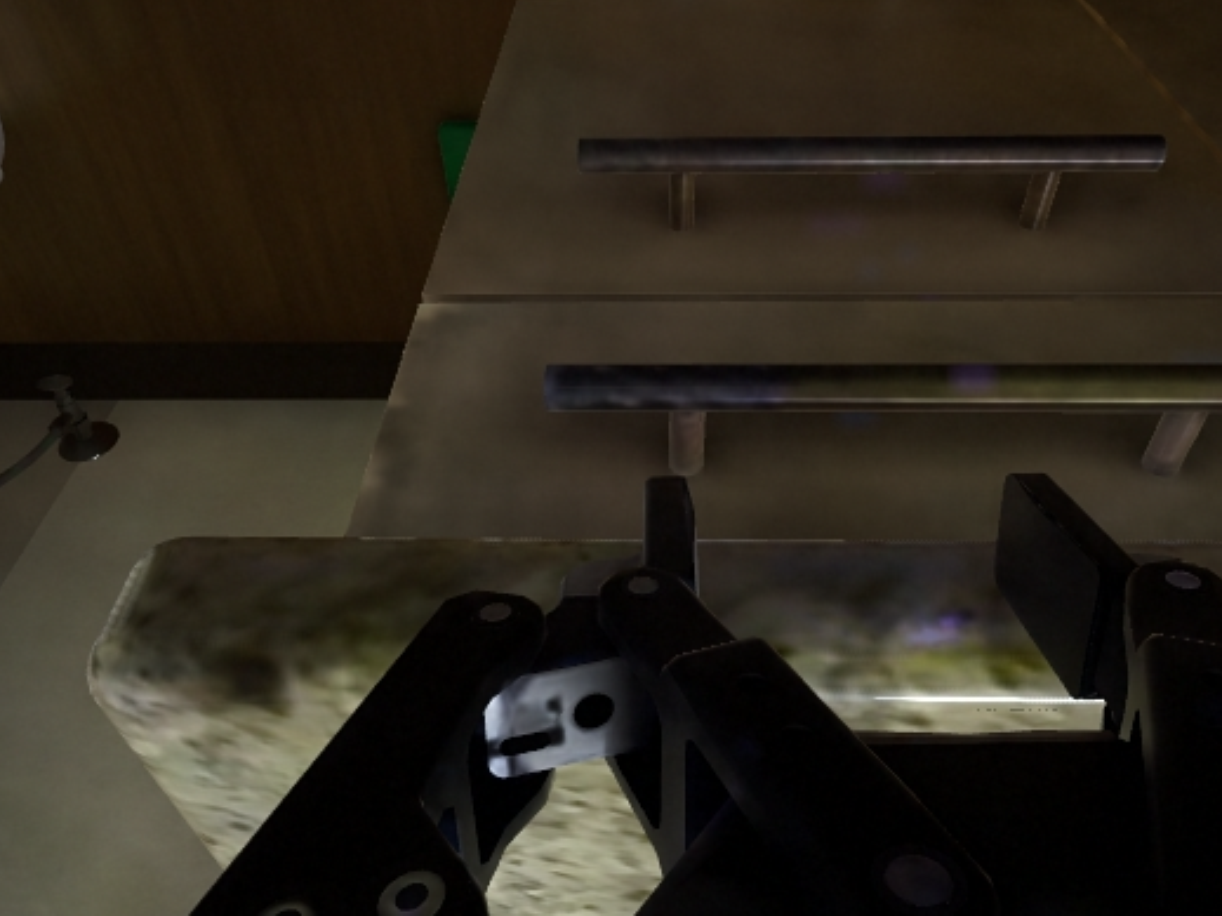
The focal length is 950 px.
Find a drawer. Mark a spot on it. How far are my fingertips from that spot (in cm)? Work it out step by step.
Where the fingertips would meet: pixel (838, 513), depth ≈ 17.1 cm
Drawer: pixel (632, 206), depth ≈ 35.3 cm
Forward = object depth - fingertip depth = 35.3 - 17.1 = 18.2 cm
Right of the fingertips ≈ -3.9 cm
Down from the fingertips ≈ -10.1 cm
Total distance = √(forward² + right² + down²) = √(18.2² + (-3.9)² + (-10.1)²) = 21.2 cm
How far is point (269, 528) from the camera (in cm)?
96.4
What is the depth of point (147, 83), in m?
0.95
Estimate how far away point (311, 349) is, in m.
1.16
